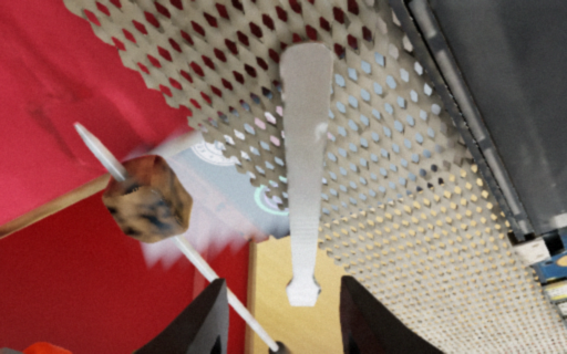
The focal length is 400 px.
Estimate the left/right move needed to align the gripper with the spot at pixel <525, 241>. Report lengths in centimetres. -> 6.8 cm to the right
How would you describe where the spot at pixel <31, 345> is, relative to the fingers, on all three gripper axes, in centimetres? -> 12.5 cm to the left; 8.4 cm down; 5.8 cm forward
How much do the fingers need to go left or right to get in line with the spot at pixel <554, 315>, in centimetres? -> 12.4 cm to the right
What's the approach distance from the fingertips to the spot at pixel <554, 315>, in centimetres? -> 4.9 cm
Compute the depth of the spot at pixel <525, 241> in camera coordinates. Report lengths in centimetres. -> 11.1 cm
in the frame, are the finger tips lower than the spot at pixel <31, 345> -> no
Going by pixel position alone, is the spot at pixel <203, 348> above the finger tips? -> no
